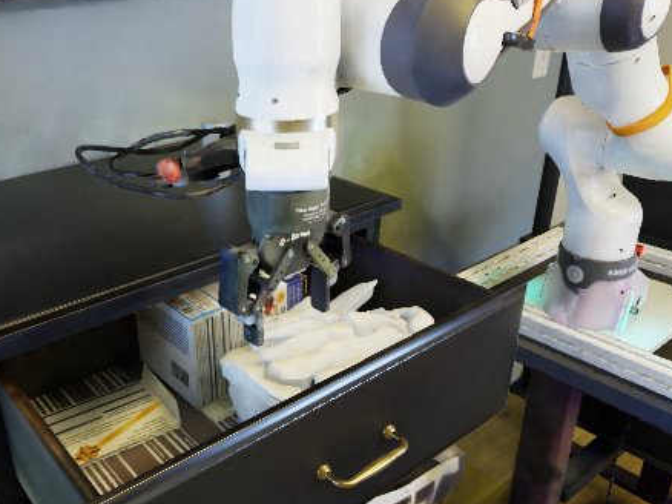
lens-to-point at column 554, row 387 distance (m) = 1.3
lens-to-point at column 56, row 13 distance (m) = 1.0
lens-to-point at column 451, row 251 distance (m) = 2.1
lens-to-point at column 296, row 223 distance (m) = 0.6
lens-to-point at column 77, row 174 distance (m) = 1.1
